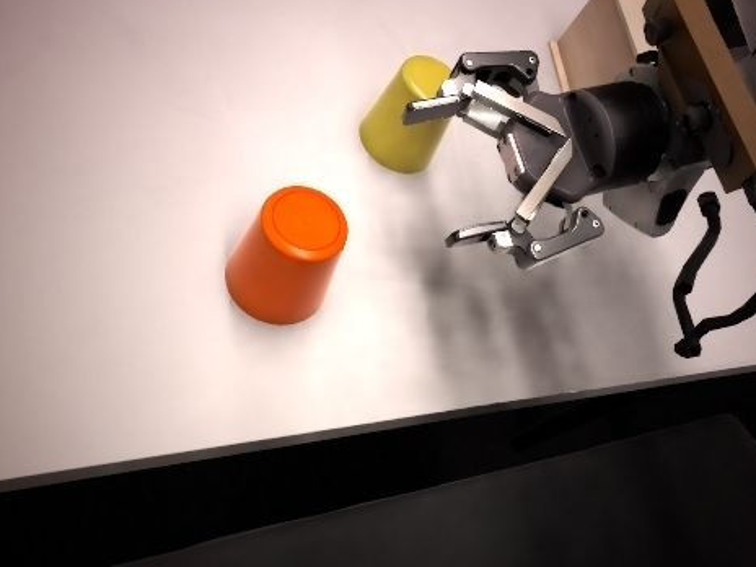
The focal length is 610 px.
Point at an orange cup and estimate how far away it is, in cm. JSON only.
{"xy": [277, 269], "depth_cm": 39.4}
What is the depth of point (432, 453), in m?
1.261
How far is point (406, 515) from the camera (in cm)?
37.0
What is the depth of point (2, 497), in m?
0.929
